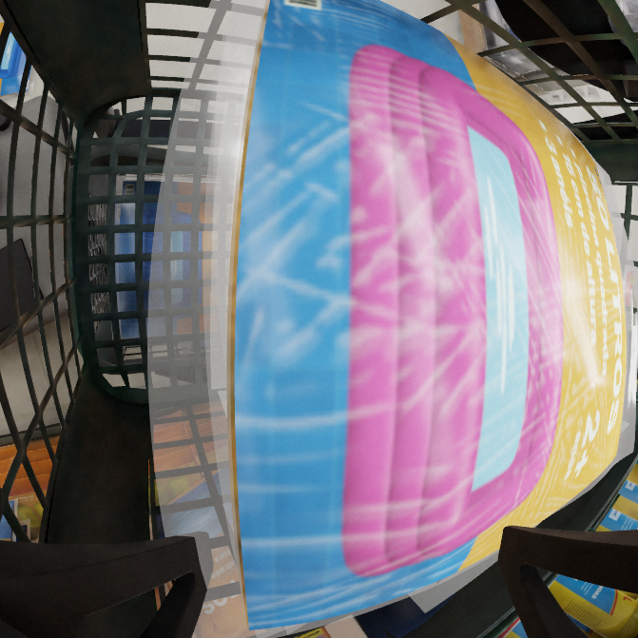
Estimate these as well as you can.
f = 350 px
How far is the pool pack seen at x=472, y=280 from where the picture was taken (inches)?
It's roughly 3.8 inches from the lens.

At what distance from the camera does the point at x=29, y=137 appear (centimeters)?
Looks like 46.8 centimeters.

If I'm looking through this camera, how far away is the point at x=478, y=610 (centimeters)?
Its depth is about 11.9 centimeters.

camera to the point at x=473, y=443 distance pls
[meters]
Somewhere near 0.096 meters.

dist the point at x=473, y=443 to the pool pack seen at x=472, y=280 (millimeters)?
Just about 50 millimeters.

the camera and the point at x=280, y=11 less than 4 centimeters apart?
Nope

